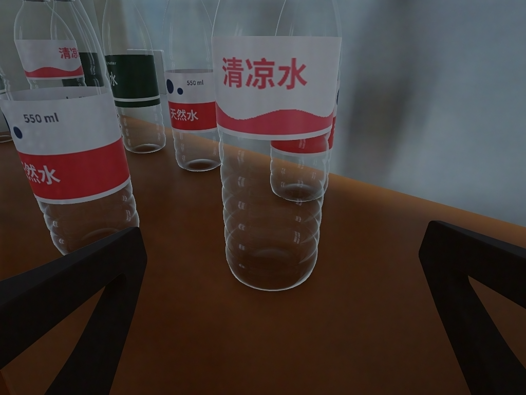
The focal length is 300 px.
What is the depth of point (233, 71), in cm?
13.9
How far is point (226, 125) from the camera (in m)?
0.15
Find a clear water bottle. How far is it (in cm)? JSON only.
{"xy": [266, 135], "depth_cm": 14.6}
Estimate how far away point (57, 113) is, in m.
0.17
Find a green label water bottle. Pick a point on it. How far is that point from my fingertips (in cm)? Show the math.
Where the fingertips would meet: at (281, 240), depth ~ 9.5 cm
Green label water bottle: at (119, 51), depth ~ 38.0 cm
Forward = object depth - fingertip depth = 38.0 - 9.5 = 28.5 cm
Right of the fingertips ~ -18.8 cm
Down from the fingertips ~ -19.9 cm
Total distance = sqrt(forward**2 + right**2 + down**2) = sqrt(28.5**2 + (-18.8)**2 + (-19.9)**2) = 39.5 cm
